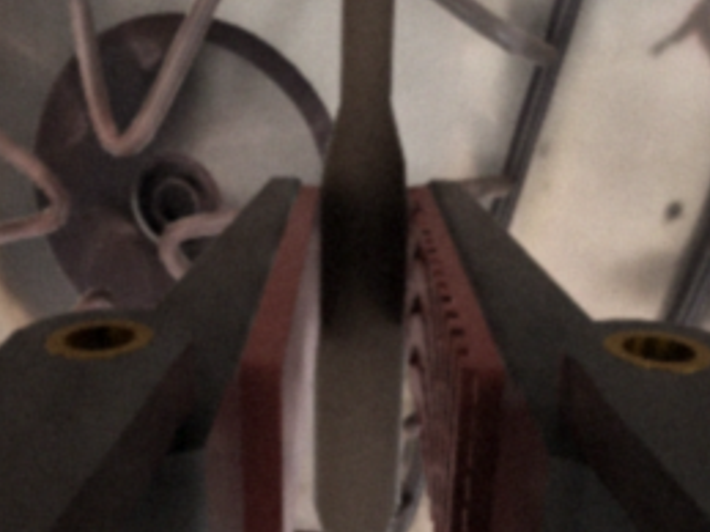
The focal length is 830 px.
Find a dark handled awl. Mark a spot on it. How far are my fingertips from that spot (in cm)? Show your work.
Where the fingertips would meet: at (362, 259), depth: about 12.4 cm
Dark handled awl: at (357, 497), depth: about 13.4 cm
Ahead = object depth - fingertip depth = 13.4 - 12.4 = 1.0 cm
Right of the fingertips: about -0.1 cm
Down from the fingertips: about 3.8 cm
Distance = sqrt(ahead^2 + right^2 + down^2) = sqrt(1.0^2 + (-0.1)^2 + 3.8^2) = 3.9 cm
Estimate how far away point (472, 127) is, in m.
0.240
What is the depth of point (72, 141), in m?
0.269
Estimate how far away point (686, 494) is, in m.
0.033
